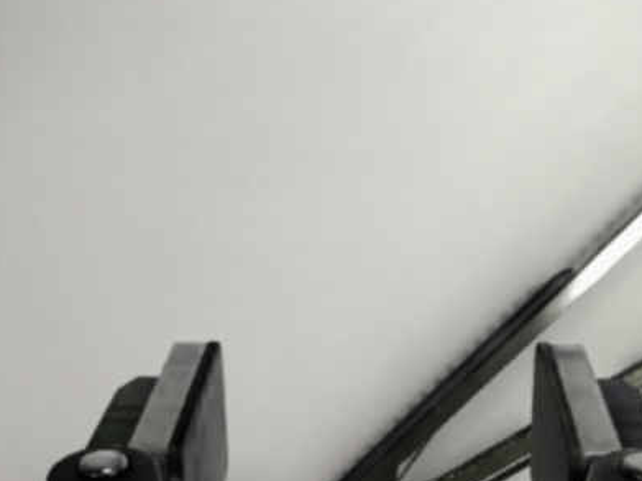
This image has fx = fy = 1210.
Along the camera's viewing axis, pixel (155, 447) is 14.1 cm out.
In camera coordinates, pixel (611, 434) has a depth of 14.1 cm.
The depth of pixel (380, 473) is 42.4 cm.
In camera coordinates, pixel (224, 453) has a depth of 17.7 cm.
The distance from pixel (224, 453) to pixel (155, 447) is 3.7 cm.
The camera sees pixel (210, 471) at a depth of 16.4 cm.
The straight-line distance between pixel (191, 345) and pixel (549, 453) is 5.2 cm.
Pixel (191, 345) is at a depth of 17.2 cm.
